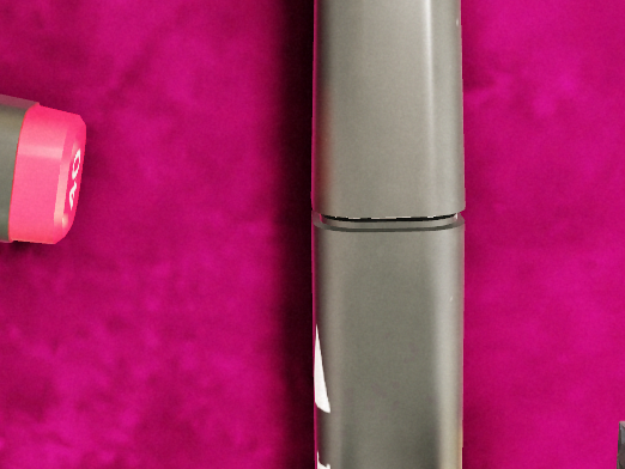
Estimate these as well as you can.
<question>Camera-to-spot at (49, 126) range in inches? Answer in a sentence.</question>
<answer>That's 4.9 in.</answer>
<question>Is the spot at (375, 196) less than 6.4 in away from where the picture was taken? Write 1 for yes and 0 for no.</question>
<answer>1</answer>
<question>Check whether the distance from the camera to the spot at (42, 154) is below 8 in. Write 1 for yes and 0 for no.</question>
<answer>1</answer>
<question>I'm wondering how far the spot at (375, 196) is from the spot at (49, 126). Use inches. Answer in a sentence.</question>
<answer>That's roughly 1.2 in.</answer>
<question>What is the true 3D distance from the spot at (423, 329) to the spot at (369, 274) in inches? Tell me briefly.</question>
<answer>Roughly 0.3 in.</answer>
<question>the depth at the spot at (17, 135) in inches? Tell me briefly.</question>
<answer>Looks like 4.8 in.</answer>
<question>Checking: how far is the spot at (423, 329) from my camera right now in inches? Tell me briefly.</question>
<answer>Close to 4.9 in.</answer>
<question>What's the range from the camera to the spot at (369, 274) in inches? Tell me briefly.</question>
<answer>4.9 in.</answer>
